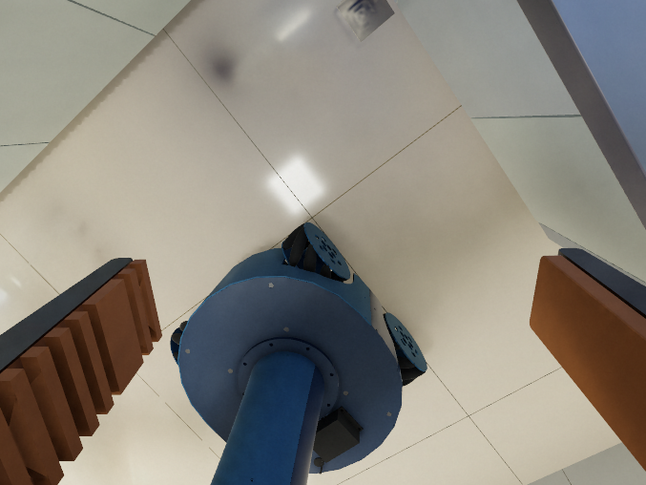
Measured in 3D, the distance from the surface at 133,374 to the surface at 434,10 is 778 mm.
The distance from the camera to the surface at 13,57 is 679 mm.
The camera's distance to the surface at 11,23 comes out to 614 mm.
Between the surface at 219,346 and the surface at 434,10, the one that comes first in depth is the surface at 434,10.
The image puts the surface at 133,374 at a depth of 66 mm.
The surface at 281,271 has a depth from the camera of 933 mm.
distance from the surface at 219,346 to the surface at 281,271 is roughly 242 mm
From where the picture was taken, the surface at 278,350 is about 950 mm away.
